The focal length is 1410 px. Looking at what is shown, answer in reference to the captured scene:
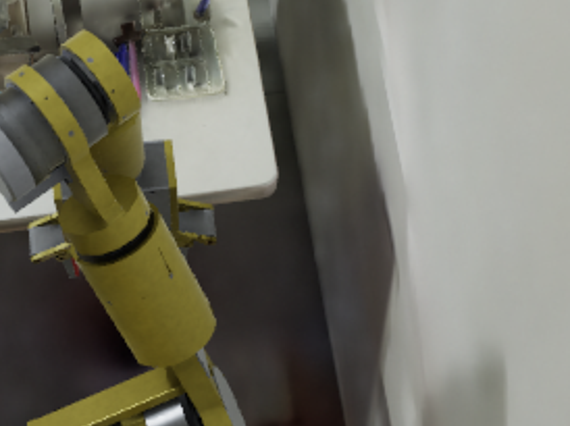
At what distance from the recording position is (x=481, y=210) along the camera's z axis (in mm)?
1170

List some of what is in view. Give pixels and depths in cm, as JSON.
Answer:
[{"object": "clear bobbin case", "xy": [177, 9], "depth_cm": 144.7}]

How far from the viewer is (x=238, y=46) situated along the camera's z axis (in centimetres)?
143.9

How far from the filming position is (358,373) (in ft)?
6.311

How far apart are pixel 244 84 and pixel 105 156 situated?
1.562 ft

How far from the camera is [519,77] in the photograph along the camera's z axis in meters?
1.021

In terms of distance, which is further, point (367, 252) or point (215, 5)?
point (367, 252)

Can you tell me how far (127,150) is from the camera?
968 mm

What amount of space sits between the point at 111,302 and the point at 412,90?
20.03 inches

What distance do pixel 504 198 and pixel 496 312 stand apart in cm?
11.5

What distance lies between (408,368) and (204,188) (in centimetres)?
34.7

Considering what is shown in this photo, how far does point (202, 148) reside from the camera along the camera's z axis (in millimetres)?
1398

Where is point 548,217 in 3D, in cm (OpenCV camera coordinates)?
(18.5, 0.3, 99.3)

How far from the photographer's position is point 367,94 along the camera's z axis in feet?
5.271

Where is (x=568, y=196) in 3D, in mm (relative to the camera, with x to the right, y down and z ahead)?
(189, -11, 942)

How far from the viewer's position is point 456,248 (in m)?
1.273
